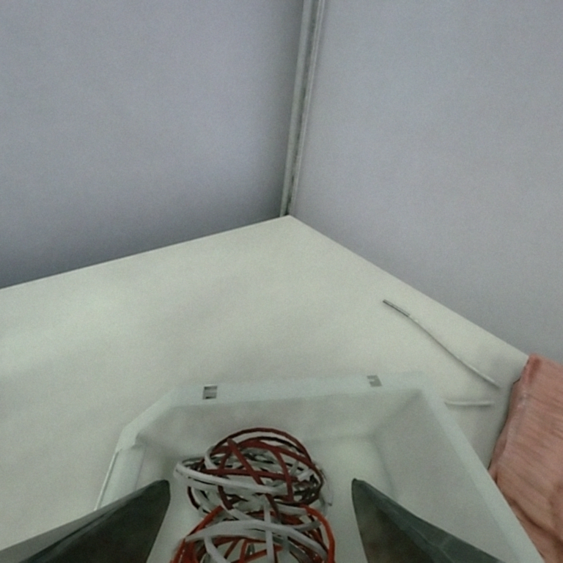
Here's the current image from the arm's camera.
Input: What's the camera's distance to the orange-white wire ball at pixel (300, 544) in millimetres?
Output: approx. 110 mm
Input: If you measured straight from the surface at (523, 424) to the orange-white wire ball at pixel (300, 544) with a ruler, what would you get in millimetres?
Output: approx. 175 mm
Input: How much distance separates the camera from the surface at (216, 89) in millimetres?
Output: approx. 306 mm
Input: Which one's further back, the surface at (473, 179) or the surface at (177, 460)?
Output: the surface at (473, 179)
